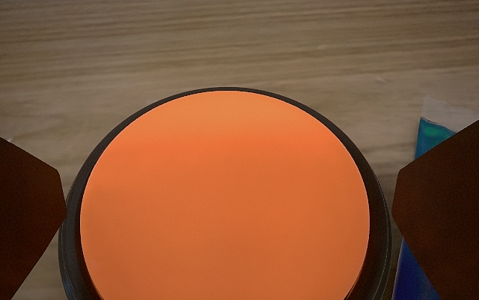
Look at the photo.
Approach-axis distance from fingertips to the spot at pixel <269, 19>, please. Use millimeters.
122 mm
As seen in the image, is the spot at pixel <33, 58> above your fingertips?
Yes
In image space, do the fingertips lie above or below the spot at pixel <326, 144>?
Below
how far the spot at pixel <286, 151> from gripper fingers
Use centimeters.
2.4 cm
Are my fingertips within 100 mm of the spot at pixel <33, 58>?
No
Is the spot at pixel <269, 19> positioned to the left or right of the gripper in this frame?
Right
